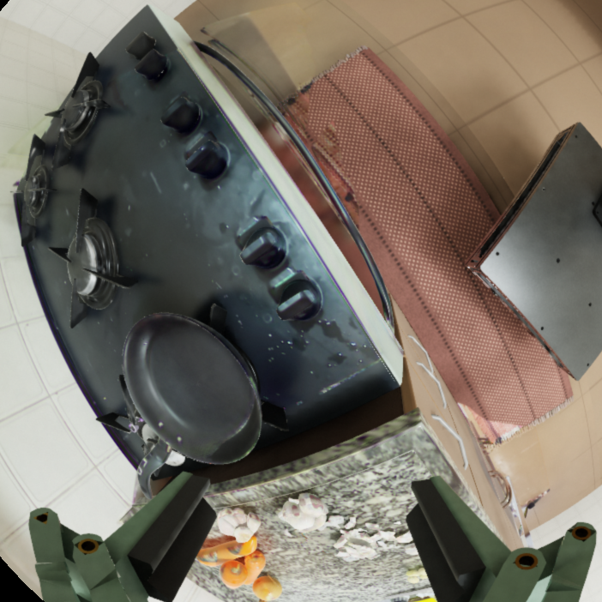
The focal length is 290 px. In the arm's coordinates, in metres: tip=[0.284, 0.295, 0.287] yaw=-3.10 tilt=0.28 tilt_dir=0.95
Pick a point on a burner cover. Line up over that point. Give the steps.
Burner cover: pixel (87, 251)
Where the gripper would land: (352, 338)
Error right in the image ≈ -0.368 m
Error up in the image ≈ 0.098 m
Image right, in the arm's axes = (cos(yaw), sin(yaw)) = (cos(-3.10), sin(-3.10)) = (-0.999, -0.042)
Image up, in the arm's axes = (-sin(yaw), cos(yaw)) = (0.042, -0.999)
Move = error right × image right + error up × image up = -0.368 × (-0.999, -0.042) + 0.098 × (0.042, -0.999) = (0.372, -0.082) m
Goal = tip + move = (0.284, 0.295) + (0.372, -0.082) = (0.656, 0.213) m
Length of the move = √(0.372² + (-0.082)²) = 0.381 m
Lined up already (within 0.02 m)? 0.381 ≥ 0.02, so no
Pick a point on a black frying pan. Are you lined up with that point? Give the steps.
Black frying pan: pixel (217, 386)
Where the gripper would land: (352, 338)
Error right in the image ≈ -0.140 m
Error up in the image ≈ -0.054 m
Image right, in the arm's axes = (cos(yaw), sin(yaw)) = (cos(-3.10), sin(-3.10)) = (-0.999, -0.042)
Image up, in the arm's axes = (-sin(yaw), cos(yaw)) = (0.042, -0.999)
Move = error right × image right + error up × image up = -0.140 × (-0.999, -0.042) + (-0.054) × (0.042, -0.999) = (0.138, 0.060) m
Goal = tip + move = (0.284, 0.295) + (0.138, 0.060) = (0.422, 0.355) m
Length of the move = √(0.138² + 0.060²) = 0.150 m
Lined up (within 0.02 m)? 0.150 ≥ 0.02, so no
